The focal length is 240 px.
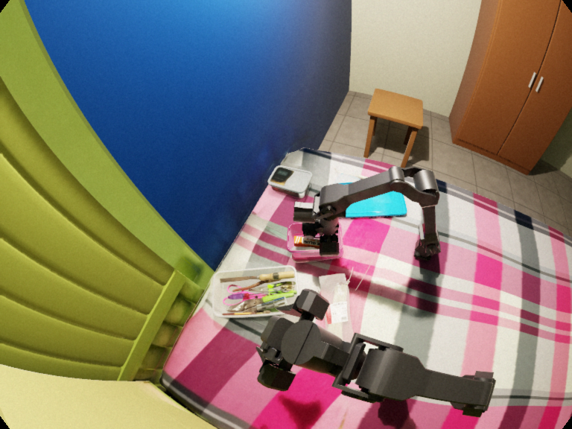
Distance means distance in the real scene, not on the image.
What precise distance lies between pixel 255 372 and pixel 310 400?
0.19 m

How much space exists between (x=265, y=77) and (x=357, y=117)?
1419 mm

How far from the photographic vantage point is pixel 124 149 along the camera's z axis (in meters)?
0.39

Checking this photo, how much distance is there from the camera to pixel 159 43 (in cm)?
36.0

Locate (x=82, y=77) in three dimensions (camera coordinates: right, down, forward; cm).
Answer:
(-33.7, -22.7, 25.0)

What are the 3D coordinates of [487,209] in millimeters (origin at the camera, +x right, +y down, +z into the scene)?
(932, -22, 843)

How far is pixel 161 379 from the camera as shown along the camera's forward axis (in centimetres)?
62.0

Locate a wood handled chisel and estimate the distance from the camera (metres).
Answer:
(271, 276), 0.760 metres

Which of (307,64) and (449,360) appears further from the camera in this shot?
(307,64)

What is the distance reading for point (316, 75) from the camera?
1244 mm

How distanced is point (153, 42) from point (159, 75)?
3.04 inches

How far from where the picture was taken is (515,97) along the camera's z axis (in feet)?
3.44

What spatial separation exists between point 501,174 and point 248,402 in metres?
2.35

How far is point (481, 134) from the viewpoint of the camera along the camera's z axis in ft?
4.78

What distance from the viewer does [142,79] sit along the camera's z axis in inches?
14.48

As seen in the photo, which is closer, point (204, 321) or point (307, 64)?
point (204, 321)

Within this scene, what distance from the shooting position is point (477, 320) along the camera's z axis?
611 millimetres

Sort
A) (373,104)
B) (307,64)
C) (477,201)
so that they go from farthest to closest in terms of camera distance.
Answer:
(373,104) → (307,64) → (477,201)
